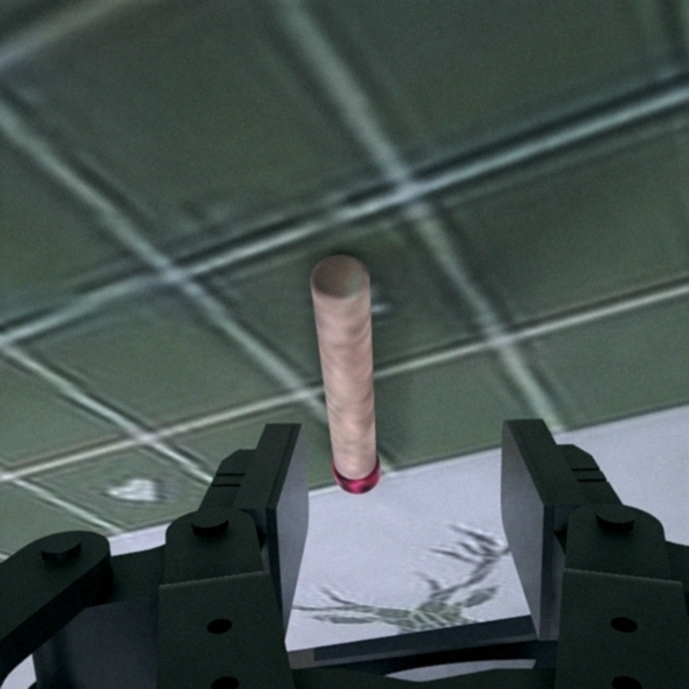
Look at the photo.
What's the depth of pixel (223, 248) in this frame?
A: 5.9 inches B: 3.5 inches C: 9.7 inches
A
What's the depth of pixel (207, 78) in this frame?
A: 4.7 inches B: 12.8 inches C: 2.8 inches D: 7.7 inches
A
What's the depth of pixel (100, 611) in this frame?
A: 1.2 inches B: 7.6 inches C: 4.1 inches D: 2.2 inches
C
